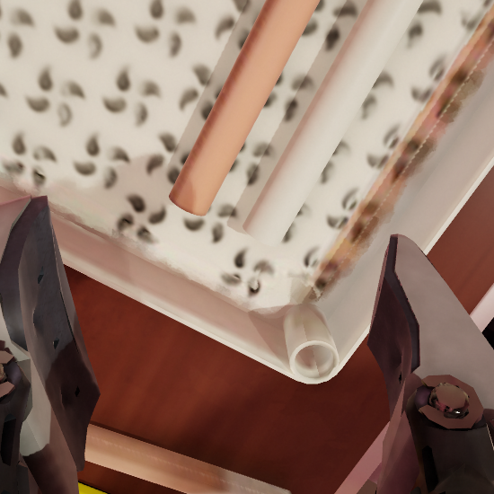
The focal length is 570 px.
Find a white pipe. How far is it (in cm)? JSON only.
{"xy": [321, 121], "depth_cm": 18.8}
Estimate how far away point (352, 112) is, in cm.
18.8
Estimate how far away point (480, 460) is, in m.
0.071
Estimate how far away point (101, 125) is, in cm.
20.6
